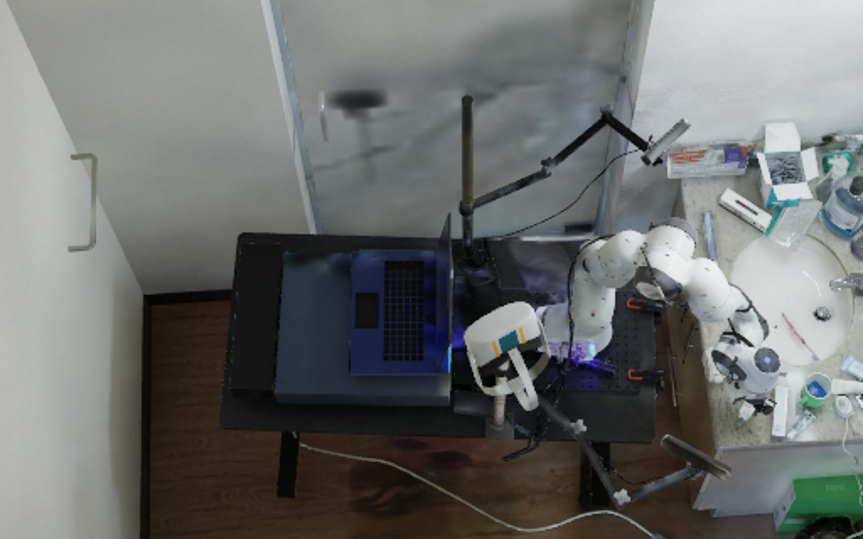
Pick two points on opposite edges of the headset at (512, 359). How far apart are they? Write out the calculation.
Physical span ≈ 19.9 cm
Edges: (473, 370), (549, 349)
Span in pixels = √((549 − 473)² + (370 − 349)²) = 79 px
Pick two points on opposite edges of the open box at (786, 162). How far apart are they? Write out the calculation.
Physical span ≈ 24.8 cm
Edges: (784, 123), (789, 206)
Span in pixels = √((789 − 784)² + (206 − 123)²) = 83 px
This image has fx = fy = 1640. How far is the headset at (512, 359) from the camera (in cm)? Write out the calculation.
Distance = focal length × physical span / span in pixels = 1640 × 19.9 / 79 = 413.1 cm
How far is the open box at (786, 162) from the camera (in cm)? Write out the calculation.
Distance = focal length × physical span / span in pixels = 1640 × 24.8 / 83 = 490.0 cm
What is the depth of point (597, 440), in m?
4.573
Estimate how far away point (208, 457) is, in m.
5.419
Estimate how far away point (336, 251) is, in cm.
481.9
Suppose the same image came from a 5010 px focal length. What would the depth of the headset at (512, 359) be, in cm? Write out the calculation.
Distance = focal length × physical span / span in pixels = 5010 × 19.9 / 79 = 1262.0 cm
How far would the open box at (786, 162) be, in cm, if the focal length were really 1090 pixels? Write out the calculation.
Distance = focal length × physical span / span in pixels = 1090 × 24.8 / 83 = 325.7 cm
